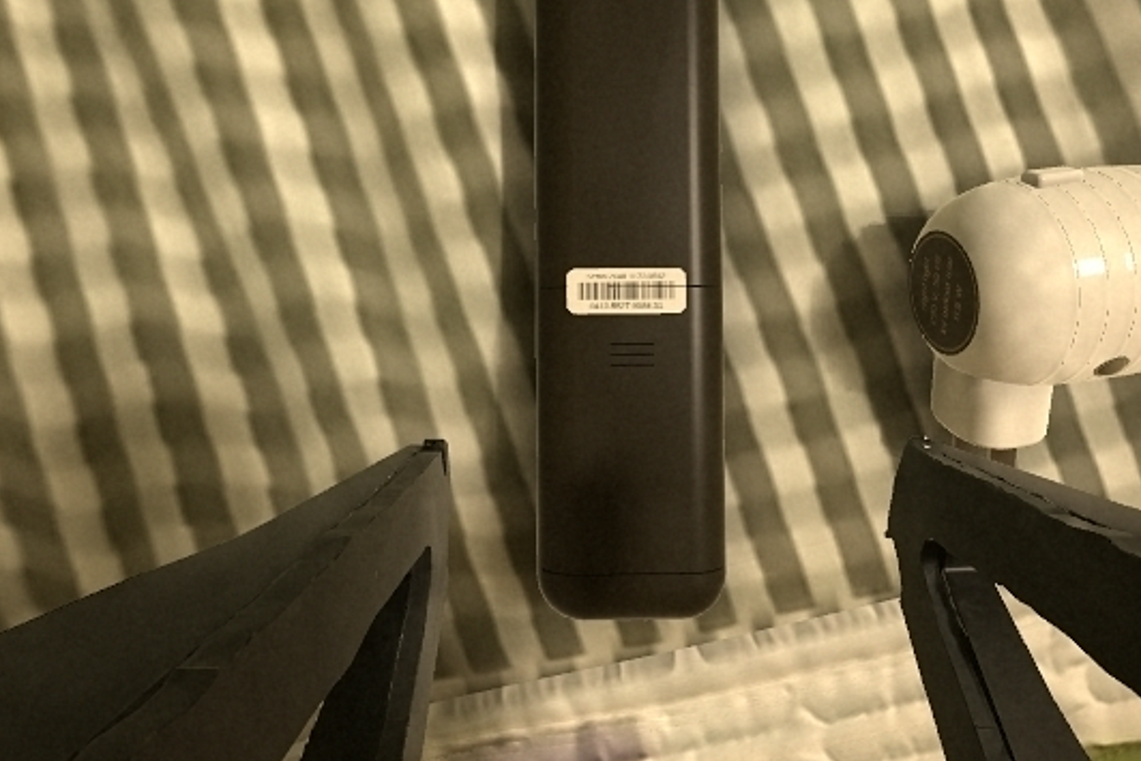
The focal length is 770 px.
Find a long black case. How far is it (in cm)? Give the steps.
Location: (625, 129)
Endpoints: (536, 266), (722, 264)
Apparent size = √((722 - 536)² + (266 - 264)²) = 186 px
Physical size ≈ 4.0 cm
Distance = focal length × physical size / apparent size = 770 × 4.0 / 186 = 16.6 cm
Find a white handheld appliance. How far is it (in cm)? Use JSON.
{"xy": [1006, 322], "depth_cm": 14.4}
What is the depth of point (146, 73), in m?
0.192
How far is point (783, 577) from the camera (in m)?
0.184
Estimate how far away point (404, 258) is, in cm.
18.8
